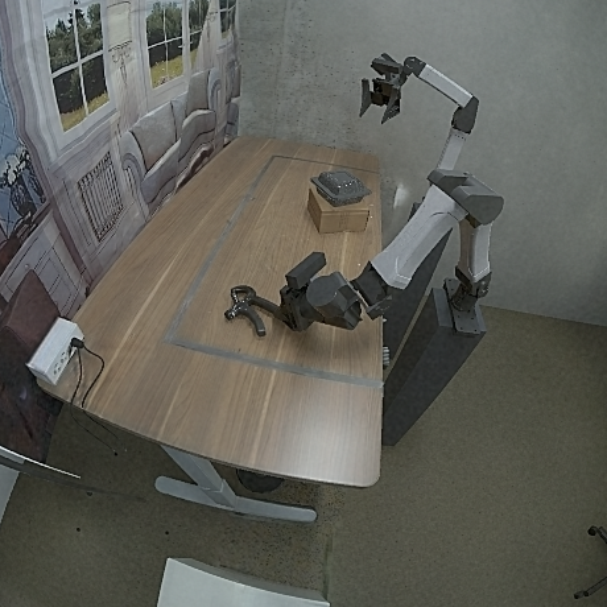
Between the brown cardboard box seen at x=337, y=221 and the clamshell container seen at x=349, y=190, the distance is 10 centimetres.
The camera's distance to the clamshell container seen at x=349, y=190 is greater than its distance to the white power outlet box seen at x=50, y=367 by 36 centimetres.
Of pixel x=405, y=137 and the black grip trainer seen at x=260, y=327, the lower depth value goes to the black grip trainer seen at x=260, y=327.
From the look of it, pixel x=605, y=60 is 80 centimetres from the camera.
The camera depth at the brown cardboard box seen at x=337, y=221 is 97 centimetres.
In this image, the depth of pixel x=459, y=457 is roughly 136 centimetres.
In camera coordinates, pixel x=7, y=94 has a depth of 32 centimetres.
